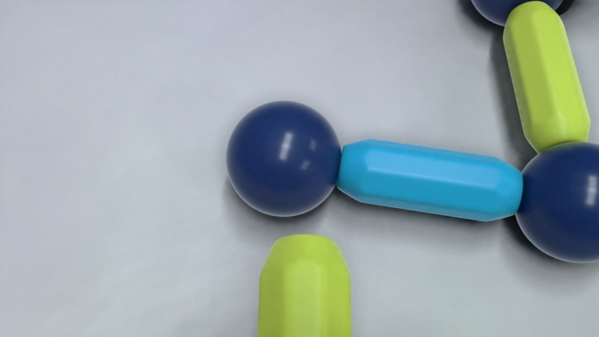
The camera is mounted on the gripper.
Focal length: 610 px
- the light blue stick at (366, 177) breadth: 19 millimeters
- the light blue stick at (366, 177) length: 52 millimeters
